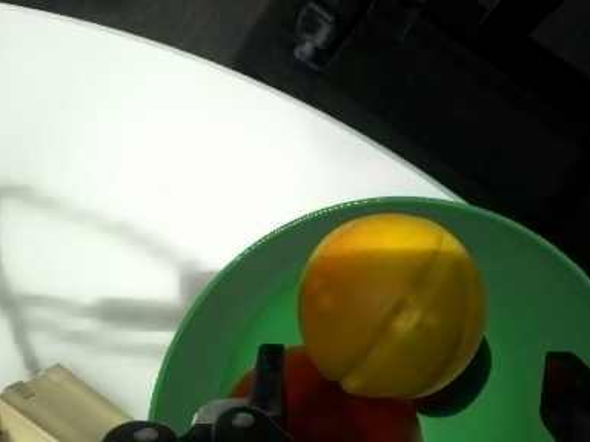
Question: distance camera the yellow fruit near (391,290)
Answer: 158 millimeters

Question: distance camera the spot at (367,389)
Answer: 164 millimeters

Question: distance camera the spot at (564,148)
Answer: 1004 millimeters

